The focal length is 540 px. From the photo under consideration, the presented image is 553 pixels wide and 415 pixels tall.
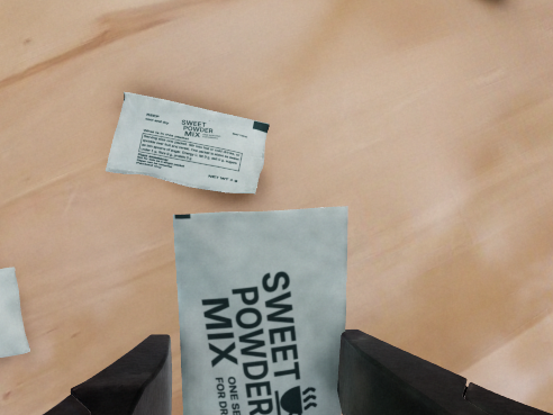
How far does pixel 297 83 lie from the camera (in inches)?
8.74

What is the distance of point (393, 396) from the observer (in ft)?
0.26

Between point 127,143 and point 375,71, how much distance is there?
11.2cm

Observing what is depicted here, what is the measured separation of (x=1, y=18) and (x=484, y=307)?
246mm

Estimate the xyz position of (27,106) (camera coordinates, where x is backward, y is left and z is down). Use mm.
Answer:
(-197, 99, -42)

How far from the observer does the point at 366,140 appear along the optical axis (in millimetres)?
225

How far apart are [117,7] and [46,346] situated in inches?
5.61

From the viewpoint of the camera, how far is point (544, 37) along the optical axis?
0.26 meters

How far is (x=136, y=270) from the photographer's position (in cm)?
19.8

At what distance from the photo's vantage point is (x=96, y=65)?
0.20 m

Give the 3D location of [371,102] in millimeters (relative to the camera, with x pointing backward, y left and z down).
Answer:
(-228, -42, -45)

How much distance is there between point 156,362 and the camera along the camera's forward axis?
8.4 cm

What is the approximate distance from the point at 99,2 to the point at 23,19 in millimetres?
34

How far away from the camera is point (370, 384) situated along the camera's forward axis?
0.09 metres

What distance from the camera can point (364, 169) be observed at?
0.22 m

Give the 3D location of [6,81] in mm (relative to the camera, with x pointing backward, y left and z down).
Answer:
(-196, 109, -53)
